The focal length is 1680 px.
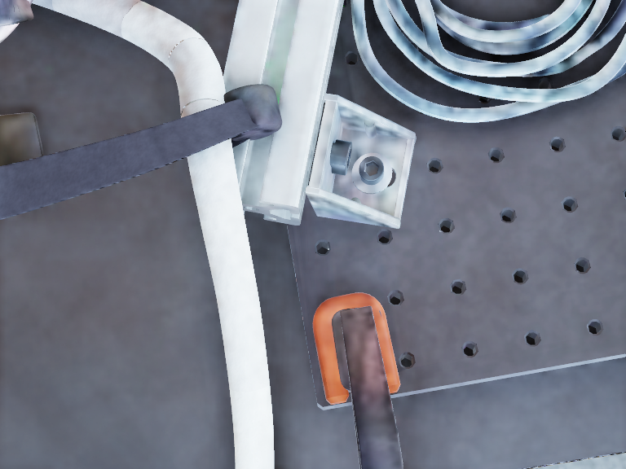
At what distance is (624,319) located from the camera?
0.67m

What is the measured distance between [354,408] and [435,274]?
0.07 m

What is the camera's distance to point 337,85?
0.69 metres

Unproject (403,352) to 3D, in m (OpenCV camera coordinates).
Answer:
(0.036, 0.047, 0.665)

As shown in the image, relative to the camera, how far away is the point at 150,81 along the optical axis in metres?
0.70

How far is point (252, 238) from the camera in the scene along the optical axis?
0.69 meters

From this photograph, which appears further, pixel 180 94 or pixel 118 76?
pixel 118 76

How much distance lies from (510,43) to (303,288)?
130mm

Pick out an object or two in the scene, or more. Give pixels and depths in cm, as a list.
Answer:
- metal bracket [350,140]: 67.4 cm
- grey cable coil [505,40]: 67.3 cm

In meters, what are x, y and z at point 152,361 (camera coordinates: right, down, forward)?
(-0.065, 0.051, 0.679)

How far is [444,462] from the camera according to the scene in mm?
670

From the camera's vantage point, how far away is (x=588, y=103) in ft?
2.25

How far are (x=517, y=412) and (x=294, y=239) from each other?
0.11 meters

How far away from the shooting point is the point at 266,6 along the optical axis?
653 millimetres

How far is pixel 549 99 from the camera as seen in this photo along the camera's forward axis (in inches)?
26.28

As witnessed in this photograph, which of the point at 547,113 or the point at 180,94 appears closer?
the point at 180,94

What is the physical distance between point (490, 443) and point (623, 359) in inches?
2.52
